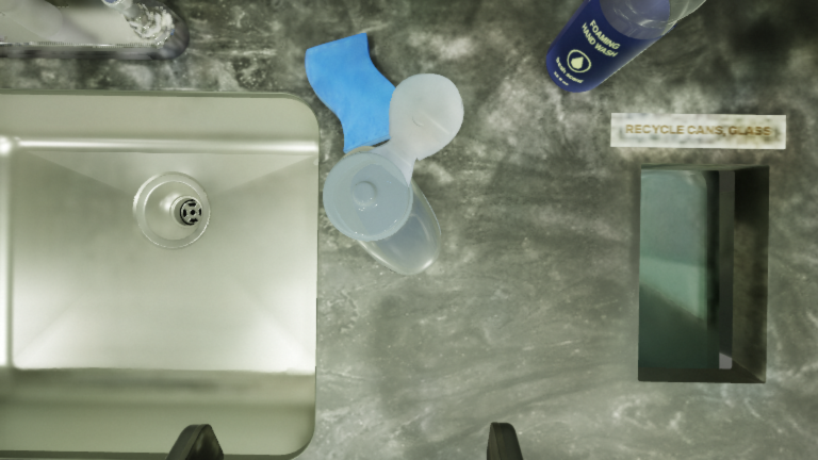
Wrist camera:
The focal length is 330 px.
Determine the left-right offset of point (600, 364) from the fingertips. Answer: That's 8.7 inches to the right.
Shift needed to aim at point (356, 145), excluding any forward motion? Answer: I'd say 1.4 inches to the left and 0.9 inches up.
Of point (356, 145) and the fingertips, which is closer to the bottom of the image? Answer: The fingertips are nearer the bottom of the image than point (356, 145).
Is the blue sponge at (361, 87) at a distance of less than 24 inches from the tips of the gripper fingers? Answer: yep
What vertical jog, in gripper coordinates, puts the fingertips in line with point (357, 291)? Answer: In gripper coordinates, the vertical correction needed to align with point (357, 291) is 4.7 inches down.
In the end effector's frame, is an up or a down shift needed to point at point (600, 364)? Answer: For pointing at point (600, 364), the required vertical shift in the gripper's own frame is down.
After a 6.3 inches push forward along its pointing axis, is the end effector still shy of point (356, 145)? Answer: yep
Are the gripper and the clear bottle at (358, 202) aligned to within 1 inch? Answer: nope
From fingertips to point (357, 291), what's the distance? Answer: 9.4 inches.
